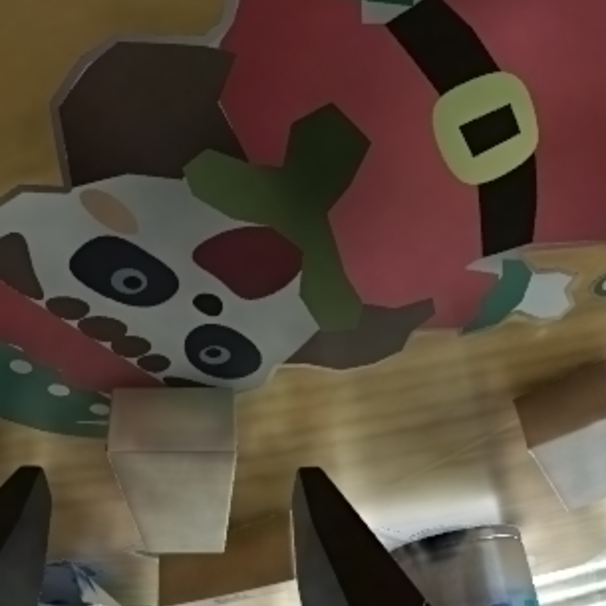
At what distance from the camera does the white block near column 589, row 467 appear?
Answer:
0.128 m
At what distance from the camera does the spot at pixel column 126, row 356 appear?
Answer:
0.092 m
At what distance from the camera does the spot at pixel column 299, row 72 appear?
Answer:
0.057 m
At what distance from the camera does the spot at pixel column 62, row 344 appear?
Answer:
0.087 m
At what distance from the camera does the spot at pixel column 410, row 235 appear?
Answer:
0.078 m
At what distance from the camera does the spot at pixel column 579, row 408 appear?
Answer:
0.108 m
